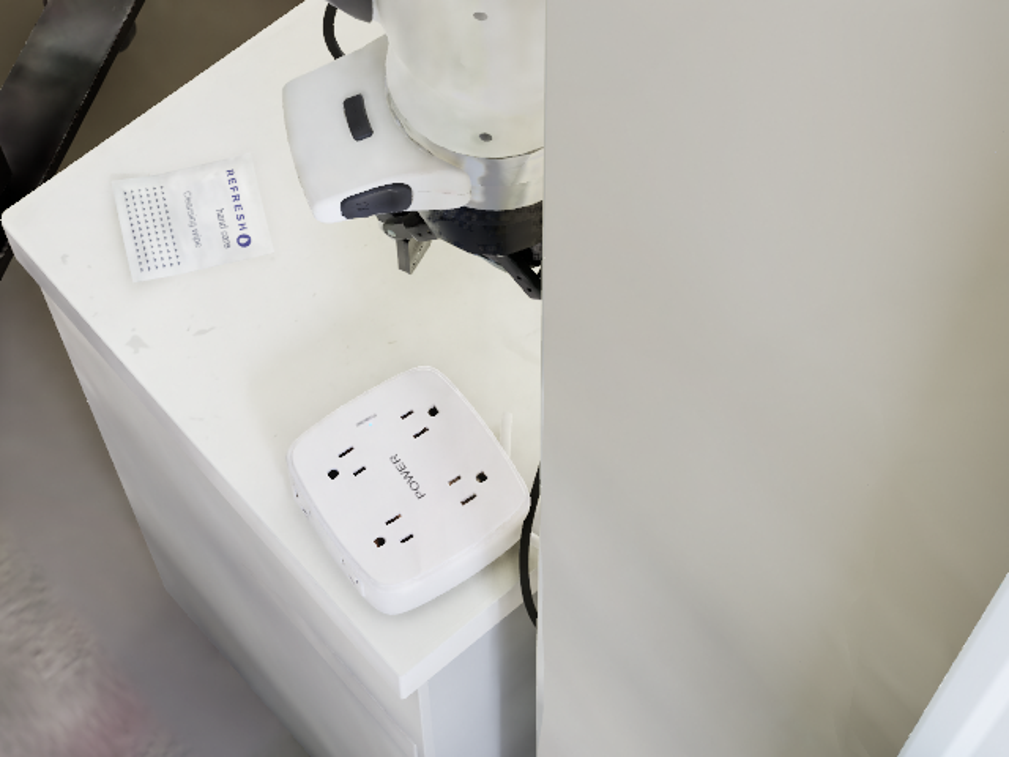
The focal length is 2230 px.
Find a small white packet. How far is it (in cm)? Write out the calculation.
Pixel: (210, 227)
Opposite edges: (121, 232), (261, 203)
Span in the image = sqrt((261 - 121)^2 + (232 - 203)^2) = 143 px
Physical span: about 8.0 cm
Depth = focal length * physical span / span in the image = 2230 * 8.0 / 143 = 124.8 cm
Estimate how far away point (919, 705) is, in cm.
68.1
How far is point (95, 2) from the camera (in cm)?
195.1
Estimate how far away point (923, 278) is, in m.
0.497
